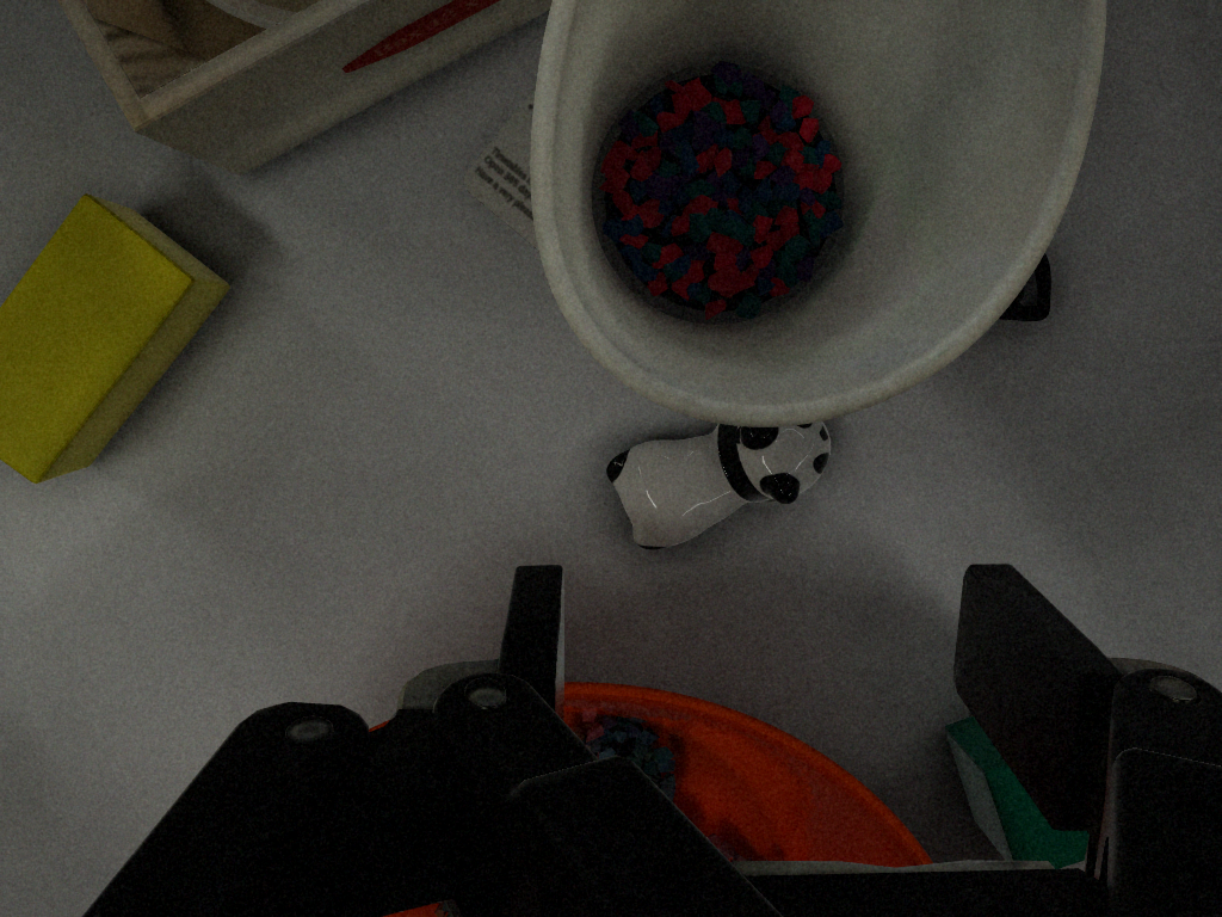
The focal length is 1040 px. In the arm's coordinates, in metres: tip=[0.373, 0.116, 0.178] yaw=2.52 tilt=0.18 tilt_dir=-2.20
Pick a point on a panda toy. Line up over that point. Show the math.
Panda toy: at (649, 493)
Going straight down, the gripper lands at: (695, 508)
Error right in the picture ≈ -0.012 m
Error up in the picture ≈ 0.004 m
Picture right, in the arm's axes = (cos(yaw), sin(yaw)) = (cos(2.52), sin(2.52)) = (-0.813, 0.582)
Picture up, in the arm's axes = (-sin(yaw), cos(yaw)) = (-0.582, -0.813)
Move = error right × picture right + error up × picture up = -0.012 × (-0.813, 0.582) + 0.004 × (-0.582, -0.813) = (0.007, -0.010) m
Goal = tip + move = (0.373, 0.116) + (0.007, -0.010) = (0.380, 0.106) m
Length of the move = √(0.007² + (-0.010)²) = 0.012 m
Already lined up (within 0.02 m)? 0.012 < 0.02, so yes
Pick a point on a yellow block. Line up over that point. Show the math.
Yellow block: at (88, 313)
Going straight down, the gripper lands at: (695, 508)
Error right in the picture ≈ -0.136 m
Error up in the picture ≈ 0.047 m
Picture right, in the arm's axes = (cos(yaw), sin(yaw)) = (cos(2.52), sin(2.52)) = (-0.813, 0.582)
Picture up, in the arm's axes = (-sin(yaw), cos(yaw)) = (-0.582, -0.813)
Move = error right × picture right + error up × picture up = -0.136 × (-0.813, 0.582) + 0.047 × (-0.582, -0.813) = (0.083, -0.117) m
Goal = tip + move = (0.373, 0.116) + (0.083, -0.117) = (0.456, -0.001) m
Length of the move = √(0.083² + (-0.117)²) = 0.143 m
Already lined up (within 0.02 m)? 0.143 ≥ 0.02, so no
